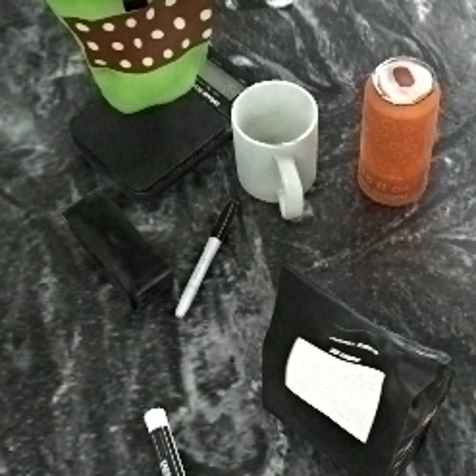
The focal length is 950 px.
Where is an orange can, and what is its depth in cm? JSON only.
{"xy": [405, 106], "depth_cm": 81.3}
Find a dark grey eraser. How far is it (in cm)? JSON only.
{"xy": [143, 276], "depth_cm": 88.5}
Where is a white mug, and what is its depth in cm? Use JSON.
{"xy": [286, 132], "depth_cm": 97.7}
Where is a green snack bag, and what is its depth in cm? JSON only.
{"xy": [151, 54], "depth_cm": 90.4}
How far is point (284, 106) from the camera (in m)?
0.948
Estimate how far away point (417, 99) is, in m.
0.814
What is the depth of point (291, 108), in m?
0.945
